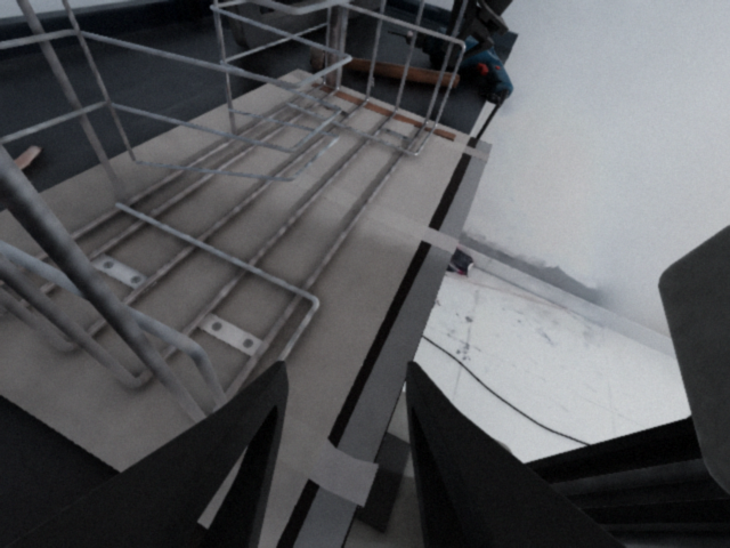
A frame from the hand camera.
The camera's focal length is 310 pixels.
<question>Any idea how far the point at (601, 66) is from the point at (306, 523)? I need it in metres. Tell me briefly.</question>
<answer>It comes to 1.260 meters.</answer>
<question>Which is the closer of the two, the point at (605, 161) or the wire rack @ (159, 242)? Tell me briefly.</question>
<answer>The wire rack @ (159, 242) is in front.</answer>
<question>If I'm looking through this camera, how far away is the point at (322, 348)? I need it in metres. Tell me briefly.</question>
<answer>Somewhere near 0.227 meters.</answer>
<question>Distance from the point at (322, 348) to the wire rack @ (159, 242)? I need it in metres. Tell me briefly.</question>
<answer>0.163 meters</answer>
